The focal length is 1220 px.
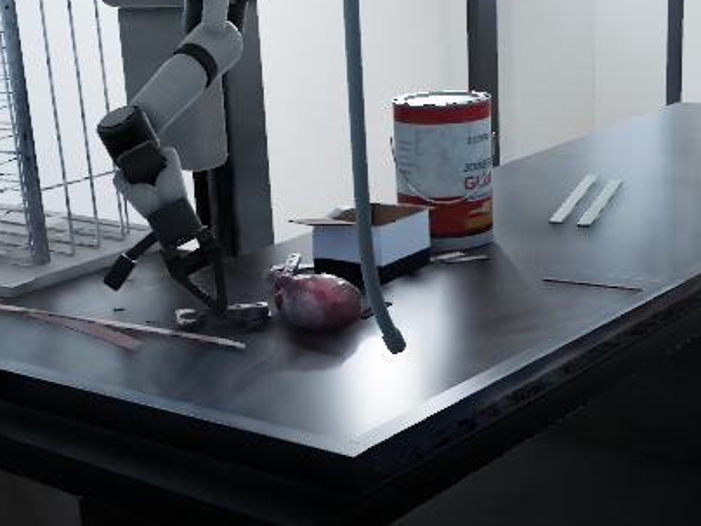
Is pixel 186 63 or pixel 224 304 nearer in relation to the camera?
pixel 224 304

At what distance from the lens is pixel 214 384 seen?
130.4 cm

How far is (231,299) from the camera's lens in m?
1.603

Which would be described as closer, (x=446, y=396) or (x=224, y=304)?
(x=446, y=396)

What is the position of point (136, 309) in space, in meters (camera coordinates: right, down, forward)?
(-0.278, 0.061, 1.581)

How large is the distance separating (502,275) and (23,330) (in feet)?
2.068

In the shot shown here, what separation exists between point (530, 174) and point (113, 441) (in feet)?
4.224

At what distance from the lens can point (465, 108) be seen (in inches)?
67.70

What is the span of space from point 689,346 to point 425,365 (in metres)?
0.729

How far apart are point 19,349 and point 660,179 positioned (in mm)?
1218

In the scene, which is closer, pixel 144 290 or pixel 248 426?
pixel 248 426

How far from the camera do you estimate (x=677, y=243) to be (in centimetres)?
175.2

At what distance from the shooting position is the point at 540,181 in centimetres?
221.3

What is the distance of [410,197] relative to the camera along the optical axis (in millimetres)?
1771

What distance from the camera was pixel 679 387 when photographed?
193.0cm

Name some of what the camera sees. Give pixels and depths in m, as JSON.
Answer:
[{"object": "wire rack", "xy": [82, 243], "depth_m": 1.842}, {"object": "red white glue tin", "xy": [460, 134], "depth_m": 1.726}, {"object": "cabinet hinge", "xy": [231, 313], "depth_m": 1.500}, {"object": "reddish offcut", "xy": [108, 337], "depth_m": 1.469}]

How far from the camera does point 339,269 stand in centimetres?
166.8

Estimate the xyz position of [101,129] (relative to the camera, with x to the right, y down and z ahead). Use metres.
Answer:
(-0.311, -0.167, 1.524)
